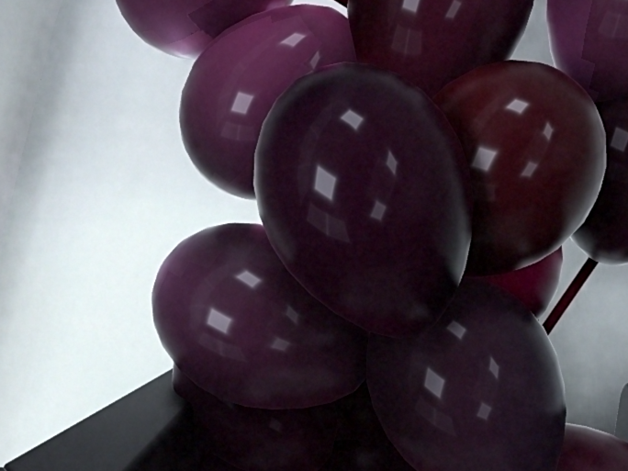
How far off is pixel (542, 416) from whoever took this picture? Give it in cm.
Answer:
7.5cm.
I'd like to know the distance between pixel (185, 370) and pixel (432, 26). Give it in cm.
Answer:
3.8cm.
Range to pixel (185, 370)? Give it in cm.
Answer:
8.3cm.
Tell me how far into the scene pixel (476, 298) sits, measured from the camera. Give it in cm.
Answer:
7.7cm.
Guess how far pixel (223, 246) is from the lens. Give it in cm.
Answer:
8.1cm.
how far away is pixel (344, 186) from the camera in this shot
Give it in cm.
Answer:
6.3cm.
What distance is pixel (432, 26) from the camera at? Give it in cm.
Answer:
8.0cm.
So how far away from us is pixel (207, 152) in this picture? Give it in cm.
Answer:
8.9cm.
